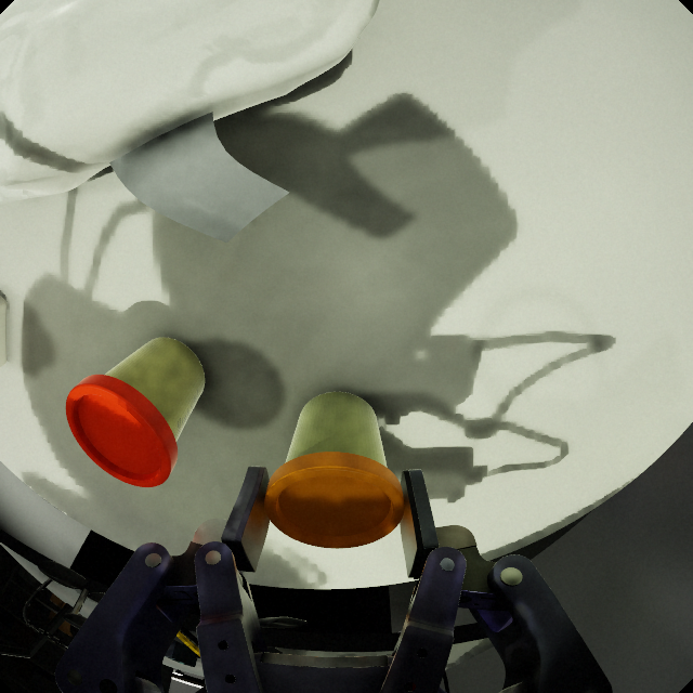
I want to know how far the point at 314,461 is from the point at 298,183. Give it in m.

roughly 0.099 meters

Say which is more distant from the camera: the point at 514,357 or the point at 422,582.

the point at 514,357

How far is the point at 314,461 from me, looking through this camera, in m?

roughly 0.100 meters

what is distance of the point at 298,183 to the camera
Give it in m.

roughly 0.114 meters

